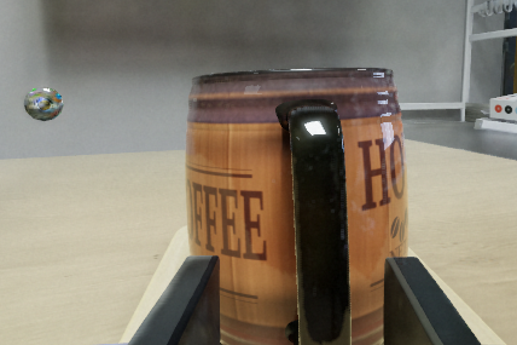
fingertip-to-cup at [315, 164] lateral offset: 0.4 centimeters right
fingertip-to-surface at [279, 224] lateral offset: 0.6 centimeters left
Aim at the cup at [315, 164] image vertical direction: Up
end effector approach offset of the surface at [279, 224]: 4.1 centimeters
the cup at [315, 164] distance along gripper axis: 1.5 centimeters
